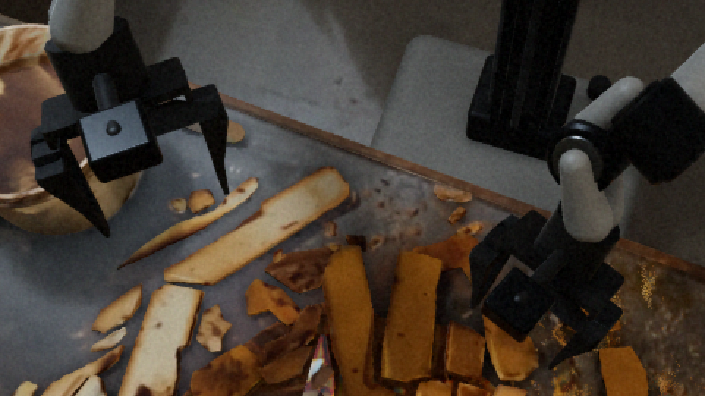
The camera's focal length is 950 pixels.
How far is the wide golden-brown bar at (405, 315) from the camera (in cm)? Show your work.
Physical size ≈ 4.5 cm
Endpoints: (386, 314), (435, 319)
Size in pixels = √((435 − 386)² + (319 − 314)²) = 49 px
Distance = focal length × physical size / size in pixels = 950 × 4.5 / 49 = 87.2 cm
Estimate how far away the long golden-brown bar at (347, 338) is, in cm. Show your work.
Physical size ≈ 3.9 cm
Endpoints: (331, 342), (373, 332)
Size in pixels = √((373 − 331)² + (342 − 332)²) = 43 px
Distance = focal length × physical size / size in pixels = 950 × 3.9 / 43 = 86.2 cm
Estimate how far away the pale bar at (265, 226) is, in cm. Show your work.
Physical size ≈ 18.5 cm
Endpoints: (181, 282), (341, 176)
Size in pixels = √((341 − 181)² + (282 − 176)²) = 192 px
Distance = focal length × physical size / size in pixels = 950 × 18.5 / 192 = 91.5 cm
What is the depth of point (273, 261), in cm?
91.3
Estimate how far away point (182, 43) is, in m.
1.92
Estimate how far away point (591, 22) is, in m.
1.98
